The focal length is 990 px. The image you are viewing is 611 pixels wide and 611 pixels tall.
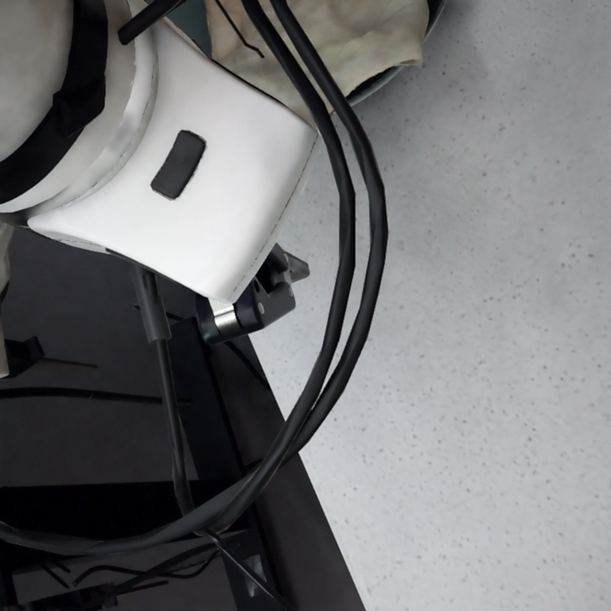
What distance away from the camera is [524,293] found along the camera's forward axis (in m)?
0.60

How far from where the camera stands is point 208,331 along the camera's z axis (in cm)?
41.3

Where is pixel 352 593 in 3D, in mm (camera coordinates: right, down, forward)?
(70, 432, 1490)

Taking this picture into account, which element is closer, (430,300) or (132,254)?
(132,254)

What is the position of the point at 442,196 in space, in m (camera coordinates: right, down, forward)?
(0.087, -0.069, 0.631)

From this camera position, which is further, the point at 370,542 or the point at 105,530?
the point at 105,530

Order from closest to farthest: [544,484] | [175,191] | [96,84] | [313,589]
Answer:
[96,84] → [175,191] → [544,484] → [313,589]

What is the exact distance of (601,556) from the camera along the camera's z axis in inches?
22.39

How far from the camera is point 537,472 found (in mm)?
587

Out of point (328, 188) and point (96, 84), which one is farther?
point (328, 188)

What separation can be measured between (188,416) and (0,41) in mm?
1325

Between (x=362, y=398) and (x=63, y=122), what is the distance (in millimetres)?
388

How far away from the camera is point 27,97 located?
0.845 feet

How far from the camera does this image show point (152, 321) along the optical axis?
345mm

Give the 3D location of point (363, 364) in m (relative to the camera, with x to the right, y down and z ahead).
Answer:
(0.037, 0.038, 0.633)

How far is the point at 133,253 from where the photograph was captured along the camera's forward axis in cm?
30.3

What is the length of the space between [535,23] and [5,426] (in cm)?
135.5

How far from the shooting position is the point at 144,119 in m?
0.30

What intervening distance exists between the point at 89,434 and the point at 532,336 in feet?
3.96

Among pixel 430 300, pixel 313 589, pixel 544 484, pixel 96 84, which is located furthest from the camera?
pixel 313 589

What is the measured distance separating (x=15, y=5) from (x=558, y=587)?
463 millimetres

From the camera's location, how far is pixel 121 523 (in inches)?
45.05

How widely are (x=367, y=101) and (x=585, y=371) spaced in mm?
227
